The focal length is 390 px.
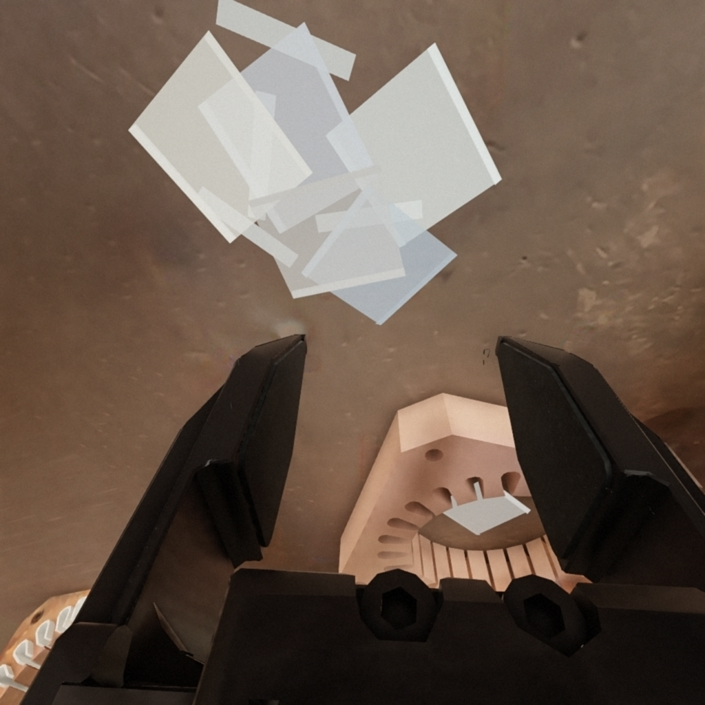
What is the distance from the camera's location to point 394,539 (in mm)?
179

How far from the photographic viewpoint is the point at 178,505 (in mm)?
52

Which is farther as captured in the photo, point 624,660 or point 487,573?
point 487,573

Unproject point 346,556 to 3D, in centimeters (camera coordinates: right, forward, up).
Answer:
(-0.3, 19.2, -10.0)

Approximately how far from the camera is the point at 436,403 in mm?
151

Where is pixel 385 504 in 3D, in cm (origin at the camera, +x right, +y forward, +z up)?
(1.4, 16.1, -6.3)

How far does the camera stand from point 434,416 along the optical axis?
147mm

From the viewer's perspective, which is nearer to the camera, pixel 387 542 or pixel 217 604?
pixel 217 604

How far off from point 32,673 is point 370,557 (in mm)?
232

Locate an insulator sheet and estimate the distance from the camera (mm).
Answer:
(345, 241), 109 mm

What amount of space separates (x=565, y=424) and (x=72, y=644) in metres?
0.07

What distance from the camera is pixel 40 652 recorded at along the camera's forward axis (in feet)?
0.79

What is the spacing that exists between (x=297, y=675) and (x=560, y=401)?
6.2 centimetres

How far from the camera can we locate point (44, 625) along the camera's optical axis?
9.89 inches

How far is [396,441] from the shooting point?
151mm

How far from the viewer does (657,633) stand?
0.03m

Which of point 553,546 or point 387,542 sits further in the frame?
point 387,542

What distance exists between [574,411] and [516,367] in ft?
0.09
